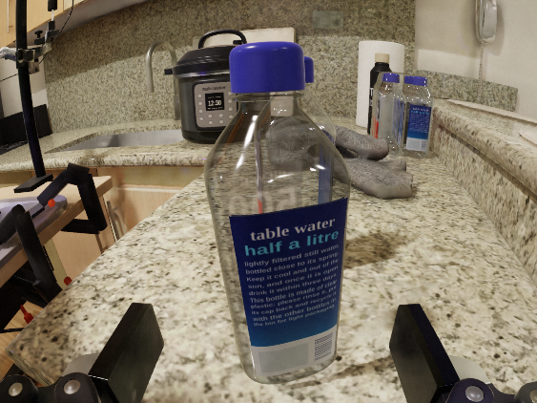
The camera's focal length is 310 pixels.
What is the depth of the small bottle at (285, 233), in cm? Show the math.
True span ≈ 5.5 cm
Edges: (216, 247), (347, 222)
Apparent span = √((347 − 216)² + (247 − 222)²) = 133 px
Depth = focal length × true span / apparent span = 310 × 5.5 / 133 = 12.8 cm
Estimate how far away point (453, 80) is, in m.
0.963
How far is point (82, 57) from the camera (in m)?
1.190
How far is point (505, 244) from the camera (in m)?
0.307
